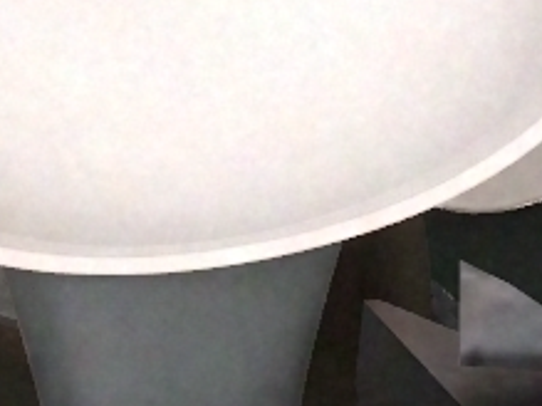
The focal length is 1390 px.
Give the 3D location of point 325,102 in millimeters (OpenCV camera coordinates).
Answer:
(6, -12, 163)

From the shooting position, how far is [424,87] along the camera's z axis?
0.161 meters

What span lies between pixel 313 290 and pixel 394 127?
0.086 ft

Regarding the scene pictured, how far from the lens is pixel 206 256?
135 millimetres

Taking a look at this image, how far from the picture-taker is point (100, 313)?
0.456ft

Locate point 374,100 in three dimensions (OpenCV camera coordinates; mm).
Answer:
(12, -12, 162)

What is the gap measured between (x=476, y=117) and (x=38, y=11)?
0.173ft

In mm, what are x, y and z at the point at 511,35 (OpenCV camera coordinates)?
(27, -19, 159)

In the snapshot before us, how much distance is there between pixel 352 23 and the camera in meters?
0.165

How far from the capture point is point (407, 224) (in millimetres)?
225

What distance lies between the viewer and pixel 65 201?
0.514 ft

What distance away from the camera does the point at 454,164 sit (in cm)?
14.4

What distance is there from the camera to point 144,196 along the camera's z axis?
0.158 metres

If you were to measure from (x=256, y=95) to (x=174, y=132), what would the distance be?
1.1cm

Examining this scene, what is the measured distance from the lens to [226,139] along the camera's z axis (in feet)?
0.533

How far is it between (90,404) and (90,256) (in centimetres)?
1.5
